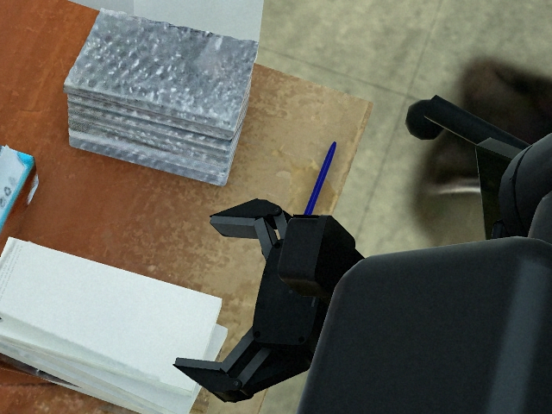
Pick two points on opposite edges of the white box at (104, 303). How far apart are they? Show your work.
Physical size ≈ 8.6 cm
Opposite edges: (86, 366), (115, 267)
Apparent size = sqrt((115 - 86)^2 + (366 - 267)^2) = 103 px
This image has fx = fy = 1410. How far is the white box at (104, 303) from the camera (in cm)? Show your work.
Distance from the camera = focal length * physical size / apparent size = 1410 * 8.6 / 103 = 117.7 cm
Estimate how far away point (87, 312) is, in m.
1.131
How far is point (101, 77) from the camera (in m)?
1.209
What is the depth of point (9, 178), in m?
1.204
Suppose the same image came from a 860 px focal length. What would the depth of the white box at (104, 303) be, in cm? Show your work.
Distance from the camera = focal length * physical size / apparent size = 860 * 8.6 / 103 = 71.8 cm
